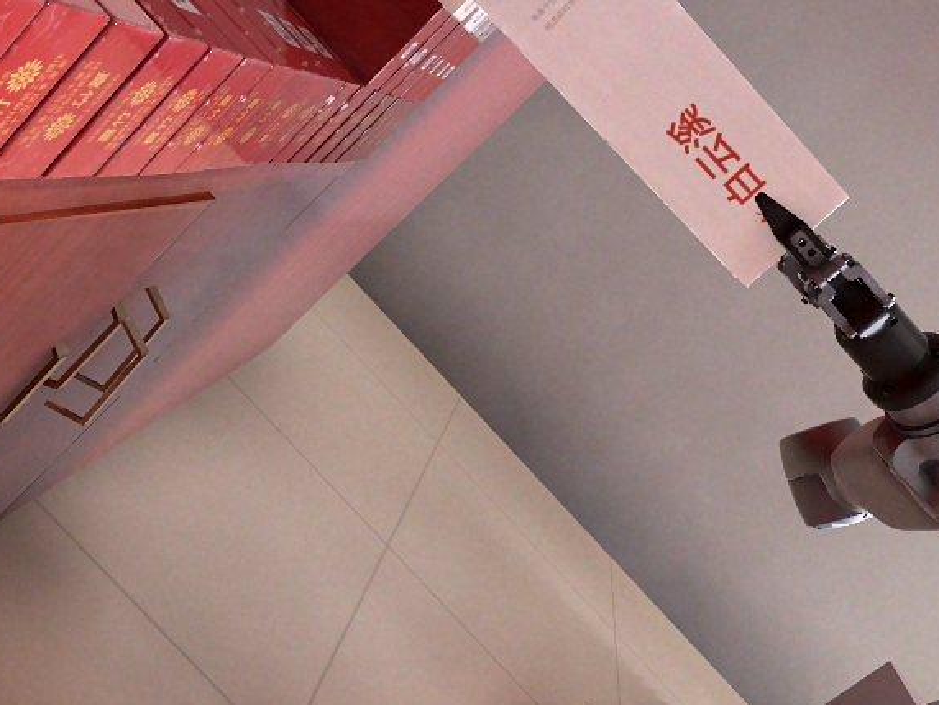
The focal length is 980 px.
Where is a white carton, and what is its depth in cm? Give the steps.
Position in the image: (600, 61)
Opposite edges: (610, 147), (716, 46)
Span in pixels = √((716 − 610)² + (147 − 46)²) = 146 px
Physical span ≈ 9.1 cm
Depth = focal length × physical span / span in pixels = 980 × 9.1 / 146 = 61.1 cm
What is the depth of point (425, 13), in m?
0.797
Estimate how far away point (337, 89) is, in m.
0.752
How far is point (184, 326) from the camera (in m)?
1.175
